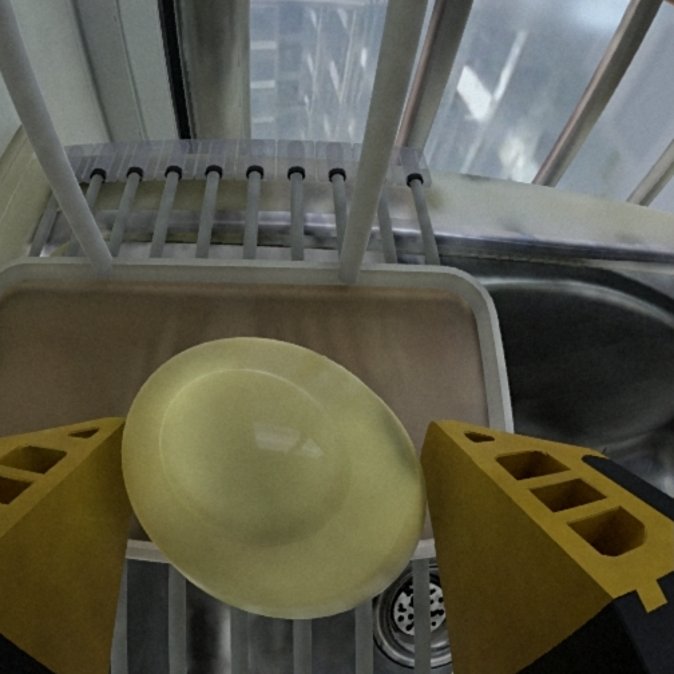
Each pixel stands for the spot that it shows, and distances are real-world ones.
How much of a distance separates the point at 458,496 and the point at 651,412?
0.30 metres

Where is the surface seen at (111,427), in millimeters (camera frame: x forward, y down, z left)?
(79, 20, 46)

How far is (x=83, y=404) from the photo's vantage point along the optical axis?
0.12 meters

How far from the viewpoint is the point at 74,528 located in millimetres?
58

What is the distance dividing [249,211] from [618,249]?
20.8cm

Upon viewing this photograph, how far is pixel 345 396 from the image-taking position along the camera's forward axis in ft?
0.25

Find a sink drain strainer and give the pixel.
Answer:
[397,586]

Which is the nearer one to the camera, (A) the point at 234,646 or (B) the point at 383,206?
(A) the point at 234,646

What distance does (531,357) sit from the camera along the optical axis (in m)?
0.27

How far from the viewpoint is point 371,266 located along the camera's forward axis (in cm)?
15.1

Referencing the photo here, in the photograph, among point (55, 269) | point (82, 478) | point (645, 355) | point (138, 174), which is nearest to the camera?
point (82, 478)

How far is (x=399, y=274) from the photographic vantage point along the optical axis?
15.5 centimetres

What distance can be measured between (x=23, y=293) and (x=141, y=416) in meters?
0.11

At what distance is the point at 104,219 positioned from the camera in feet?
0.56

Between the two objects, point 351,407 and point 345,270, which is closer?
point 351,407

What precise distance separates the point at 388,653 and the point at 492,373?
278 millimetres

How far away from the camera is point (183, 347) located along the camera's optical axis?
0.14 meters

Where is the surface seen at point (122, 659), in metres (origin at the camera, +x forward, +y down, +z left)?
(0.101, 0.108, 0.065)
